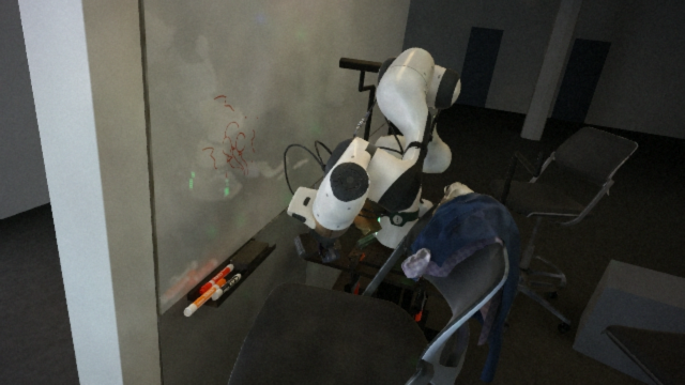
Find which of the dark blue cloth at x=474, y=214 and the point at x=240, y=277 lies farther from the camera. point at x=240, y=277
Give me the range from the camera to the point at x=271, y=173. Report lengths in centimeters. 121.1
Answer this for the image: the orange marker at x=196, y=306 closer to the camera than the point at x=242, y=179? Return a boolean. true
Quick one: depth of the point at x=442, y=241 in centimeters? 89.6
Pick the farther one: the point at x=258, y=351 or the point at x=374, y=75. point at x=374, y=75
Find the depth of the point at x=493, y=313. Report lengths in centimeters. 84.9
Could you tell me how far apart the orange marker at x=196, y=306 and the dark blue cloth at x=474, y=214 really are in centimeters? 64.4
